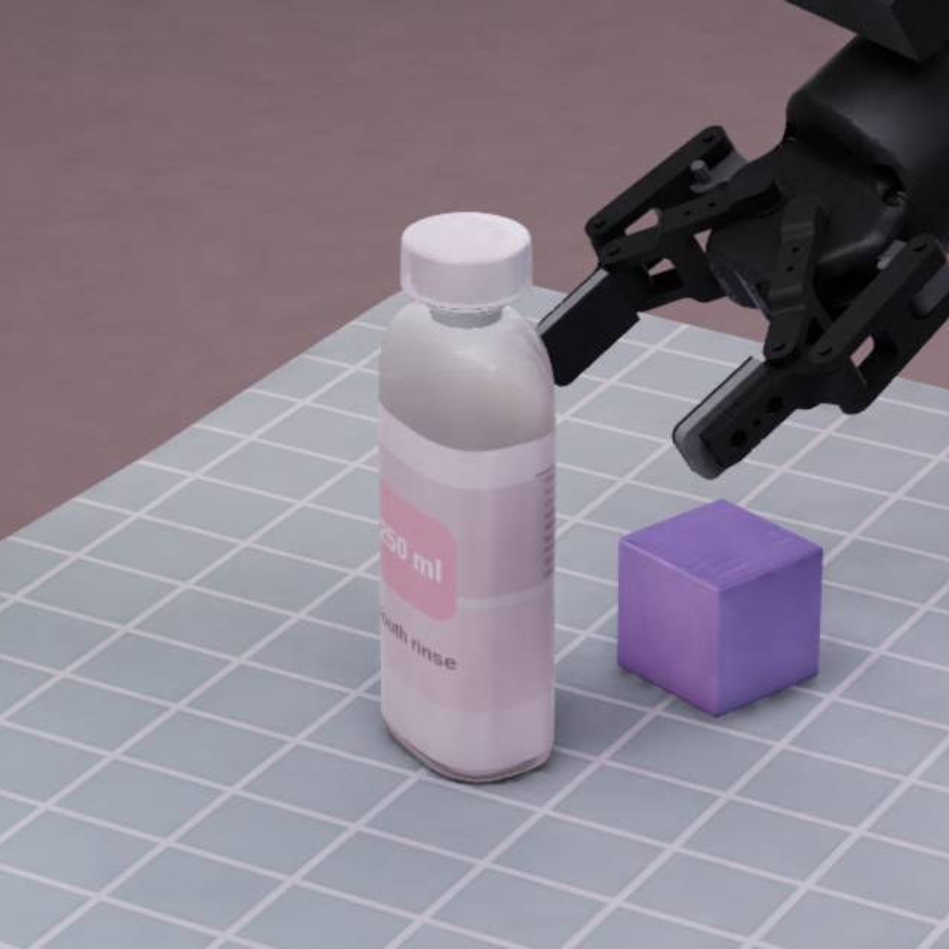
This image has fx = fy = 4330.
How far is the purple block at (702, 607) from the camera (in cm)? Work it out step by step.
Actual span ≈ 6.9 cm
Opposite edges: (618, 606), (821, 609)
Span in pixels = √((821 − 618)² + (609 − 606)²) = 203 px
Depth = focal length × actual span ÷ span in pixels = 4330 × 6.9 ÷ 203 = 147.2 cm
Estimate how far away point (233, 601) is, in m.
1.538
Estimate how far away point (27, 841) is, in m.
1.385
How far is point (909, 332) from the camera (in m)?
1.382
